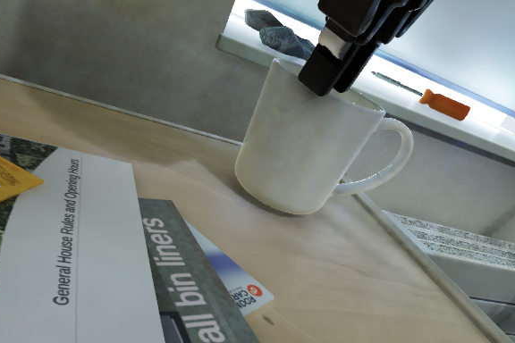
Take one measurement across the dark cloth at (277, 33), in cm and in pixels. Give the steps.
Actual size: about 3.4 cm
Edges: (268, 46), (283, 25)
Apparent size = sqrt((283 - 268)^2 + (46 - 25)^2) = 26 px
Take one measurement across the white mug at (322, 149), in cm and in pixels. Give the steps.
Actual size: about 12.5 cm
Edges: (250, 123), (394, 175)
Apparent size = sqrt((394 - 250)^2 + (175 - 123)^2) = 153 px
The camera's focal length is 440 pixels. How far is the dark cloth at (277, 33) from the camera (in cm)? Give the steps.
Depth = focal length * actual size / apparent size = 440 * 3.4 / 26 = 57.5 cm
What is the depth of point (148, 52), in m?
0.50
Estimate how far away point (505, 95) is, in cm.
116.3
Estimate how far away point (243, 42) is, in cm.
52.0
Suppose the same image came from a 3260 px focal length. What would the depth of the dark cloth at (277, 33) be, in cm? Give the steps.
Depth = focal length * actual size / apparent size = 3260 * 3.4 / 26 = 426.3 cm
